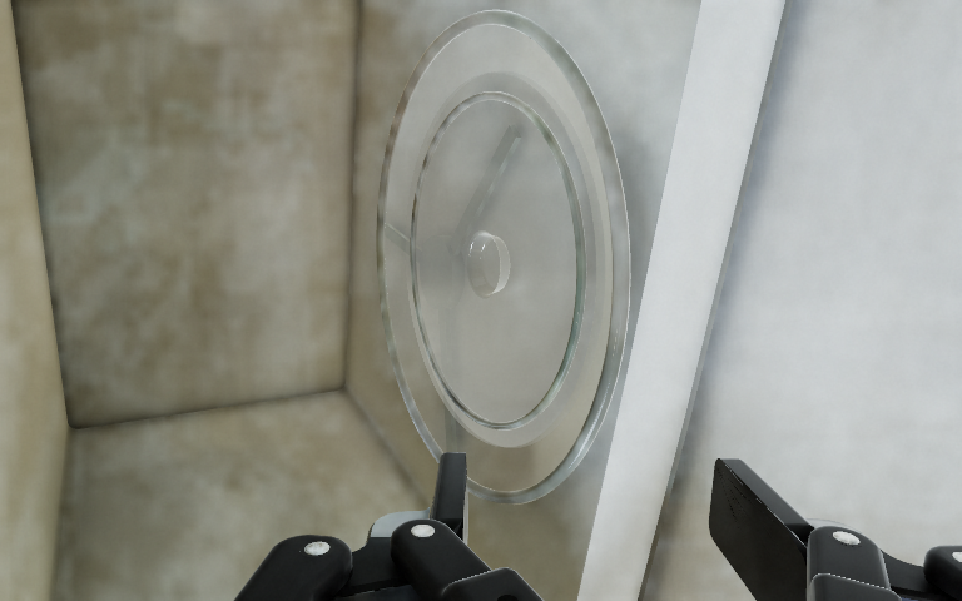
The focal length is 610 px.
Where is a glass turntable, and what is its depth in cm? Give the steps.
Pixel: (482, 236)
Edges: (502, 10), (502, 504)
Size in pixels = 504 − 10 = 494 px
Actual size ≈ 22.1 cm
Distance from the camera = focal length × actual size ÷ size in pixels = 610 × 22.1 ÷ 494 = 27.3 cm
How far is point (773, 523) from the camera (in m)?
0.128
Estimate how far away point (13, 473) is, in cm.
25.2
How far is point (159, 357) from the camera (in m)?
0.473
